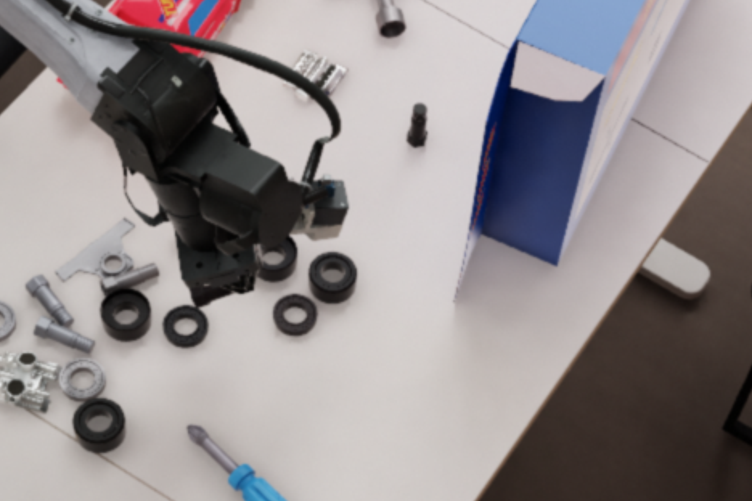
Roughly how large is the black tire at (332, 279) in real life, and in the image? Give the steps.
Physical span: about 4.9 cm
Edges: (332, 252), (332, 303)
Span in pixels = 303 - 252 = 51 px
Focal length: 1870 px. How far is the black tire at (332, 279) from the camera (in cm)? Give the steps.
Depth = focal length * physical span / span in pixels = 1870 * 4.9 / 51 = 179.7 cm
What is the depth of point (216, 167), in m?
1.440
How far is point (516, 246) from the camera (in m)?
1.811
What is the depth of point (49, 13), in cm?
139.1
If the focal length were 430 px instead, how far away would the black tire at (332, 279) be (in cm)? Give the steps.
Depth = focal length * physical span / span in pixels = 430 * 4.9 / 51 = 41.3 cm
